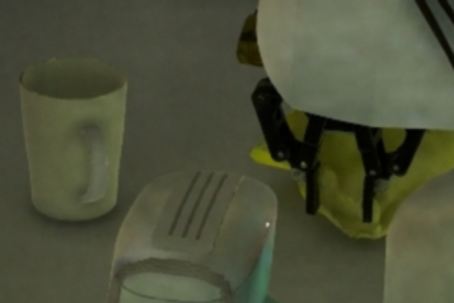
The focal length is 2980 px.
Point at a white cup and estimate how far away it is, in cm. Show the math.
Location: (67, 155)
Edges: (73, 57), (73, 220)
Size in the image = 220 - 57 = 163 px
True size ≈ 12.7 cm
Distance from the camera = focal length × true size / size in the image = 2980 × 12.7 / 163 = 232.2 cm
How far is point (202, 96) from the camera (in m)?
2.505
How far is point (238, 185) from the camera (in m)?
1.793
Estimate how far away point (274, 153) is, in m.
2.236
